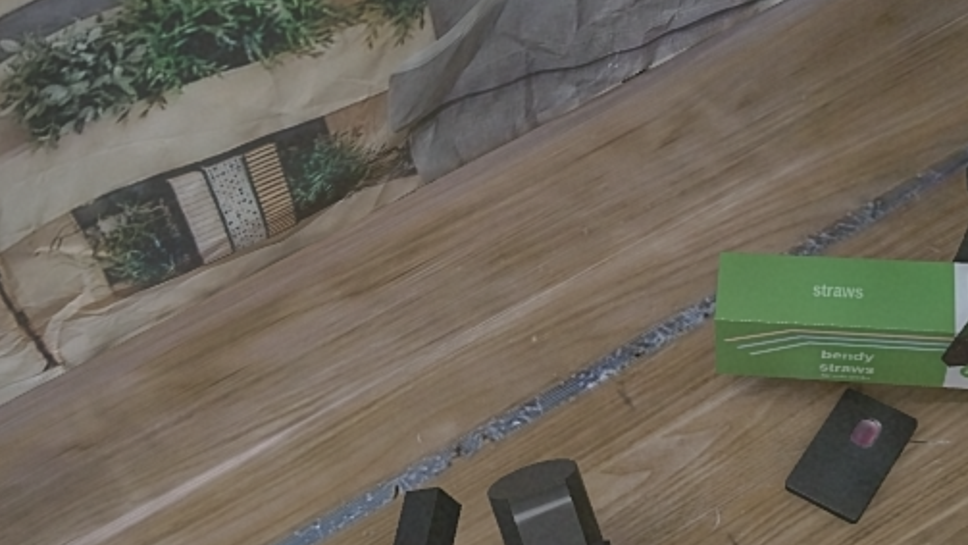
How wide do my fingers need to spread to hold the black card holder, in cm? Around 6.2 centimeters
